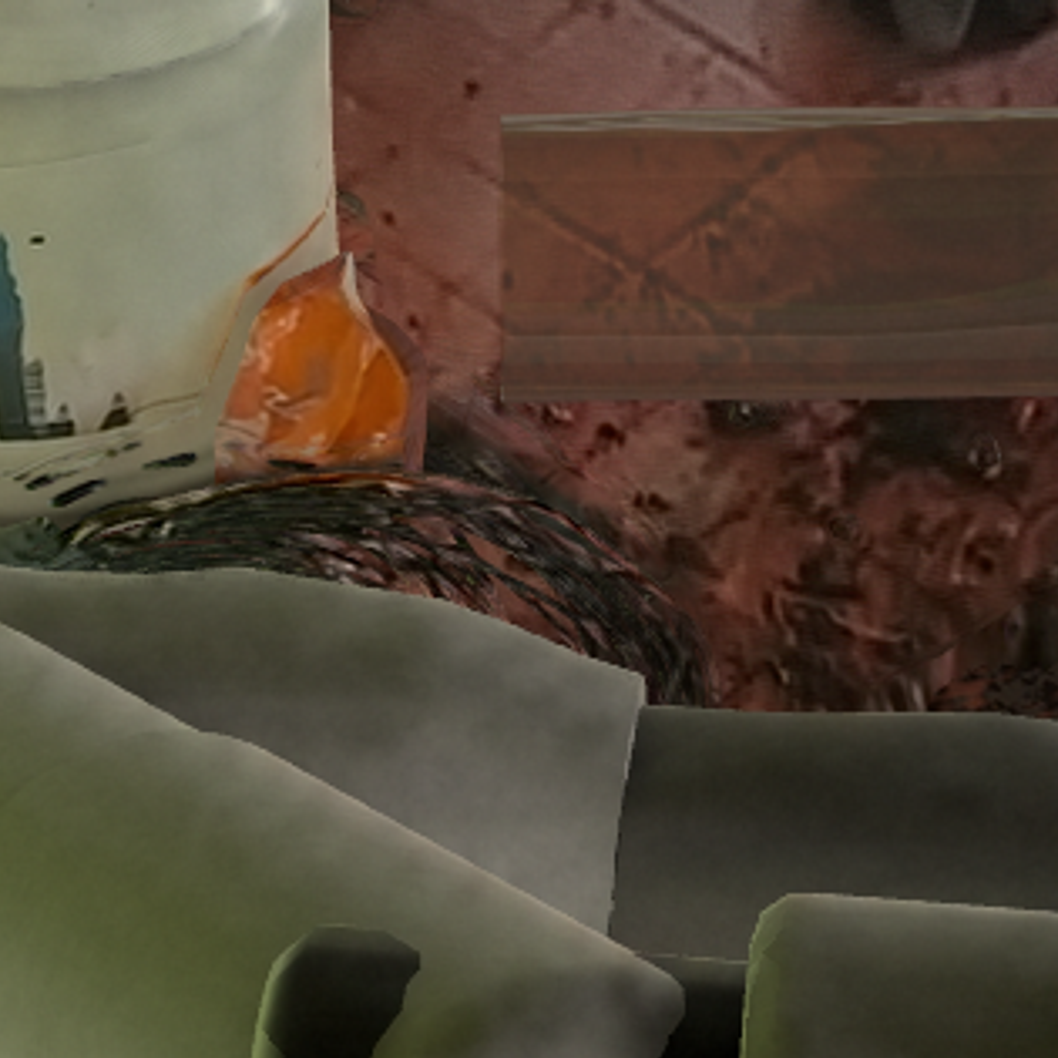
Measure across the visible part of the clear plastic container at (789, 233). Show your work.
Real size ~ 8.6 cm
Edge pixels: (788, 108), (791, 399)
Size in pixels = sqrt((791 - 788)**2 + (399 - 108)**2) = 291 px
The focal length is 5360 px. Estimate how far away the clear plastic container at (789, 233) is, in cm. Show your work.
Distance from the camera = focal length * real size / size in pixels = 5360 * 8.6 / 291 = 158.4 cm
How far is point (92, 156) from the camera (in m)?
1.462
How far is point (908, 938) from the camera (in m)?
0.819
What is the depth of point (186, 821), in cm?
91.9
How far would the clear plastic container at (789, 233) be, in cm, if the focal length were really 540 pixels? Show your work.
Distance from the camera = focal length * real size / size in pixels = 540 * 8.6 / 291 = 16.0 cm
